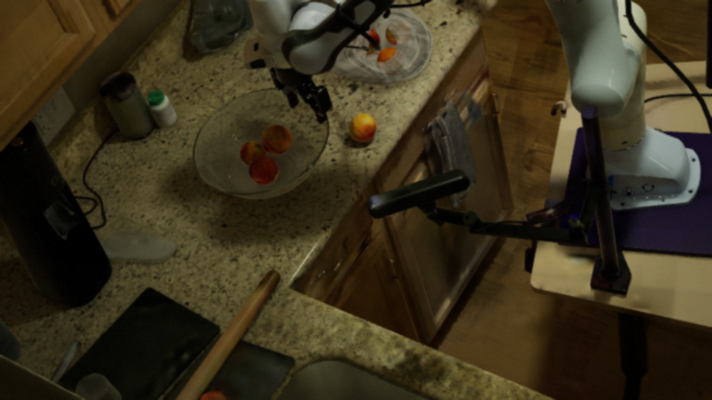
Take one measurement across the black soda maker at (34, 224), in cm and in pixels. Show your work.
Actual span ≈ 15.3 cm
Edges: (10, 238), (77, 201)
Span in pixels = √((77 - 10)² + (238 - 201)²) = 77 px
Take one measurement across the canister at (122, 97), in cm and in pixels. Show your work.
Actual span ≈ 16.4 cm
Edges: (111, 74), (143, 138)
Span in pixels = √((143 - 111)² + (138 - 74)²) = 72 px
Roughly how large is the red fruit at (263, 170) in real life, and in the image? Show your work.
Actual span ≈ 6.4 cm
Edges: (248, 170), (279, 170)
Span in pixels = 279 - 248 = 31 px
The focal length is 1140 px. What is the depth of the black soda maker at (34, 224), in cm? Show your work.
Distance from the camera = focal length · actual span / span in pixels = 1140 · 15.3 / 77 = 226.5 cm
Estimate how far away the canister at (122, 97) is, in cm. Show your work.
Distance from the camera = focal length · actual span / span in pixels = 1140 · 16.4 / 72 = 259.7 cm
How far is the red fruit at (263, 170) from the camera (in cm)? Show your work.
Distance from the camera = focal length · actual span / span in pixels = 1140 · 6.4 / 31 = 235.4 cm
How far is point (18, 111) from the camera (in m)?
1.980
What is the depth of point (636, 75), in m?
2.024
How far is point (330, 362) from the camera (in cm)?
217.1
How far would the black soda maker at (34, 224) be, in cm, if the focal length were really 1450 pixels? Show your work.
Distance from the camera = focal length · actual span / span in pixels = 1450 · 15.3 / 77 = 288.1 cm
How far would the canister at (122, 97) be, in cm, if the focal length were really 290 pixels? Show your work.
Distance from the camera = focal length · actual span / span in pixels = 290 · 16.4 / 72 = 66.1 cm
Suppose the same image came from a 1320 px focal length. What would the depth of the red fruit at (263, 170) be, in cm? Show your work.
Distance from the camera = focal length · actual span / span in pixels = 1320 · 6.4 / 31 = 272.5 cm
